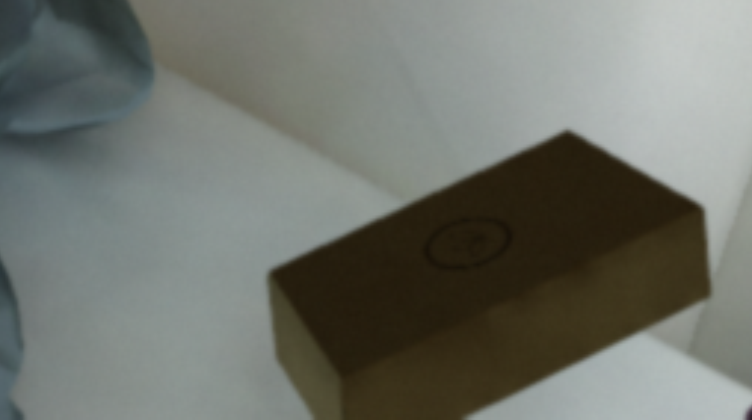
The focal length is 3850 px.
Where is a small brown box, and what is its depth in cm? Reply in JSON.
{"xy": [525, 258], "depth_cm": 74.5}
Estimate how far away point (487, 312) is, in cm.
72.9
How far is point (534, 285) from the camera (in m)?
0.735
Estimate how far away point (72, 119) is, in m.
0.776
